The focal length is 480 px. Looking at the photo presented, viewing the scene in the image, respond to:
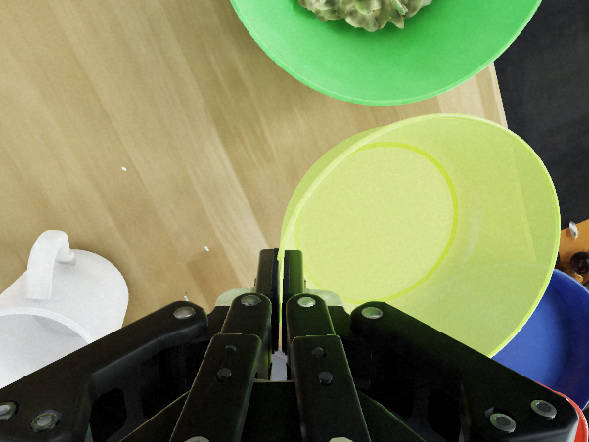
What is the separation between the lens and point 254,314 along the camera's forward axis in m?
0.13

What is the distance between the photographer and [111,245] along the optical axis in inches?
11.87

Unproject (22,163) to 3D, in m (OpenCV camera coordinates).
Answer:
(-0.158, -0.033, 0.278)

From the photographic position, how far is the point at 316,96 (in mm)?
288

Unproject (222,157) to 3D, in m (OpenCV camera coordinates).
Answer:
(-0.044, -0.039, 0.293)

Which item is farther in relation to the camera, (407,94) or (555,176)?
(555,176)

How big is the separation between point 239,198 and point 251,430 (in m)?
0.22

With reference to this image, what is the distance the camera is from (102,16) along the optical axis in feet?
0.85

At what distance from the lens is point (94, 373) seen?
11.1 cm

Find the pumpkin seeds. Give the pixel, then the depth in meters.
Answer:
(358,16), 0.261 meters

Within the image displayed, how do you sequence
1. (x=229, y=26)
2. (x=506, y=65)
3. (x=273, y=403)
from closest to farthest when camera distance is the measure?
(x=273, y=403), (x=229, y=26), (x=506, y=65)

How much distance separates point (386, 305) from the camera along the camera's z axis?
13.7 cm

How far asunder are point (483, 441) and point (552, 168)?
1.24 meters

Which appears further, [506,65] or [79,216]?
[506,65]

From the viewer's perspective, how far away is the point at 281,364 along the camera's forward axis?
0.32 metres

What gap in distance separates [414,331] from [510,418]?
33 mm

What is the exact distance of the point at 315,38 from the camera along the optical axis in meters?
0.26

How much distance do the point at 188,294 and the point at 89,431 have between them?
21.5 centimetres
